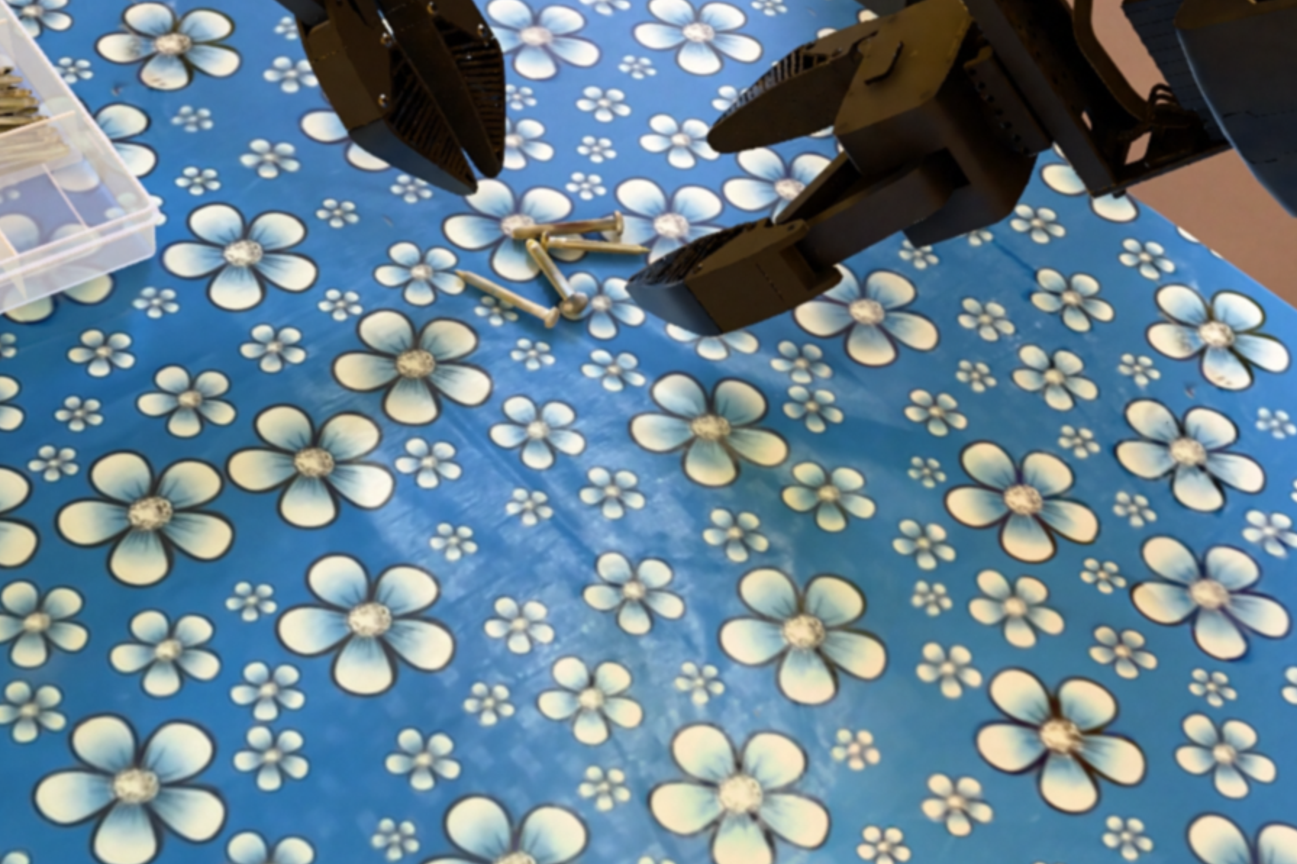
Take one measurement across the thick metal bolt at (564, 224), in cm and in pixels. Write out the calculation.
Actual size ≈ 4.5 cm
Edges: (518, 226), (624, 223)
Apparent size = √((624 − 518)² + (226 − 223)²) = 106 px
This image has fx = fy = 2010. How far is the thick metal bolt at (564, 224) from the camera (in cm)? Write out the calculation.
Depth = focal length × actual size / apparent size = 2010 × 4.5 / 106 = 85.3 cm
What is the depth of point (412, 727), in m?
0.705
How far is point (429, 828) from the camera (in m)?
0.680
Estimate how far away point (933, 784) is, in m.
0.720
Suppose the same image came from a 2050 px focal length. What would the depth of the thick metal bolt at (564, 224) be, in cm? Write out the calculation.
Depth = focal length × actual size / apparent size = 2050 × 4.5 / 106 = 87.0 cm
